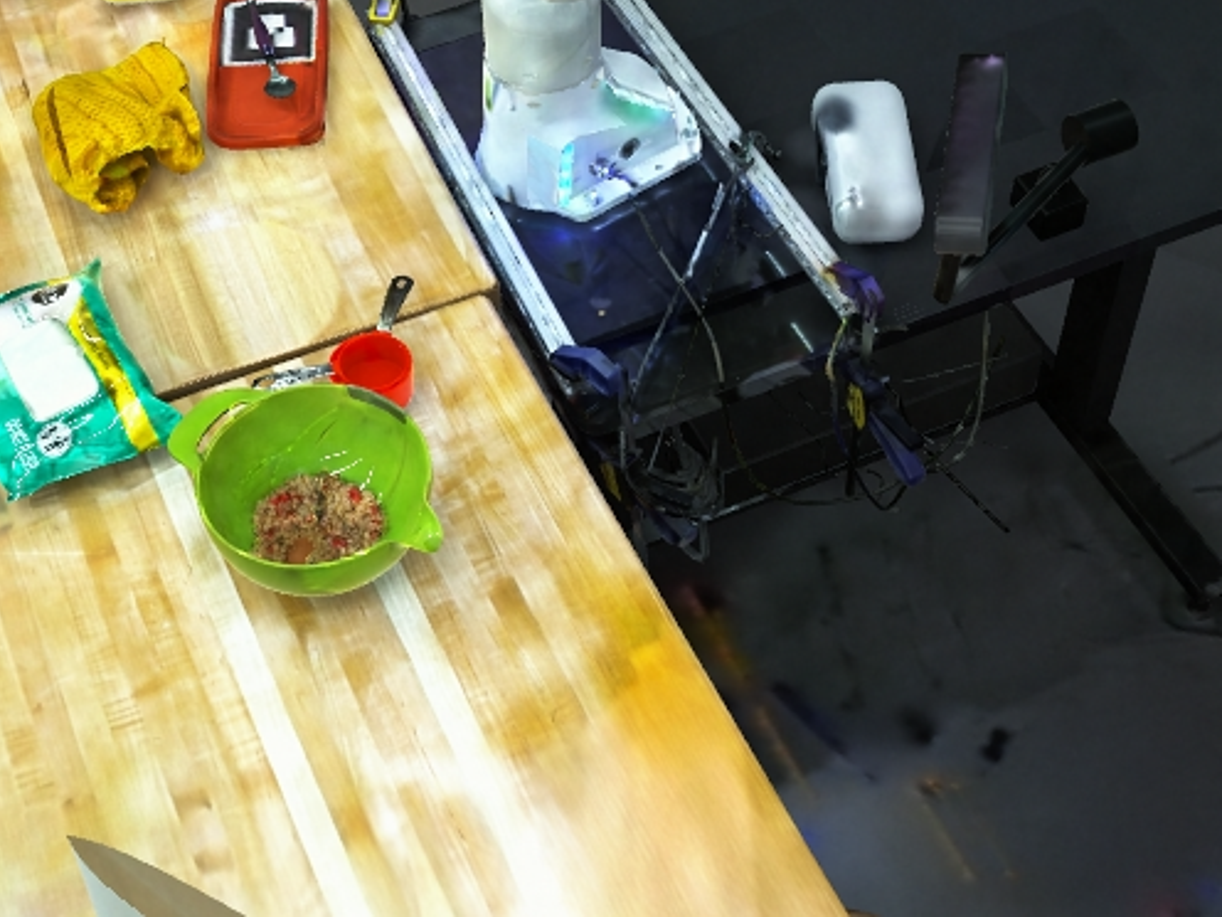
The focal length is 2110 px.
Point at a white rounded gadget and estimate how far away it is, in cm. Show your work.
Pixel: (880, 151)
Edge pixels: (815, 172), (913, 153)
Size in pixels = sqrt((913 - 815)^2 + (172 - 153)^2) = 100 px
Physical size: about 9.6 cm
Distance from the camera = focal length * physical size / size in pixels = 2110 * 9.6 / 100 = 202.6 cm
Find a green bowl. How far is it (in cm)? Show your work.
Pixel: (380, 464)
Edge pixels: (204, 528), (418, 428)
Size in pixels = sqrt((418 - 204)^2 + (528 - 428)^2) = 236 px
Physical size: about 19.3 cm
Distance from the camera = focal length * physical size / size in pixels = 2110 * 19.3 / 236 = 172.6 cm
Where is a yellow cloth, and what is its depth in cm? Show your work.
Pixel: (109, 163)
Edge pixels: (44, 162), (191, 105)
Size in pixels = sqrt((191 - 44)^2 + (162 - 105)^2) = 158 px
Physical size: about 14.9 cm
Distance from the camera = focal length * physical size / size in pixels = 2110 * 14.9 / 158 = 199.0 cm
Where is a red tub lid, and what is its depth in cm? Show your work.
Pixel: (301, 11)
Edge pixels: (210, 64), (327, 64)
Size in pixels = 327 - 210 = 117 px
Physical size: about 11.9 cm
Distance from the camera = focal length * physical size / size in pixels = 2110 * 11.9 / 117 = 214.6 cm
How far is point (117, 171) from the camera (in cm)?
200.9
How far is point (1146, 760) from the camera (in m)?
2.64
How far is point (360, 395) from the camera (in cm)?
172.5
